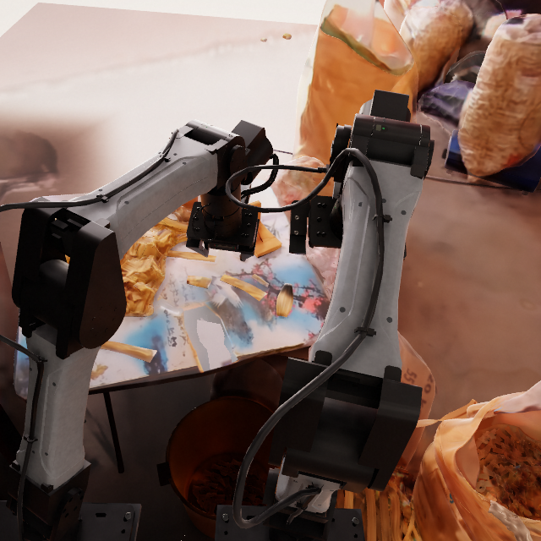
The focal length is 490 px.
What distance is the amber-brown bucket @ column 205, row 424 from the camera at?
(A) 0.26m
(B) 0.54m
(C) 0.12m
(D) 1.15m
Answer: D
what is distance of the spot at column 269, row 532 to the camera
(A) 1.31m
(B) 0.67m
(C) 0.34m
Answer: B
Can you estimate how far the amber-brown bucket @ column 205, row 424 is from the barrel-shaped strip @ column 287, row 292?
(A) 1.36m
(B) 0.39m
(C) 0.73m
Answer: B
Is the separation between the spot at column 353, row 81 and the camera under 4m?
(A) No
(B) Yes
Answer: B
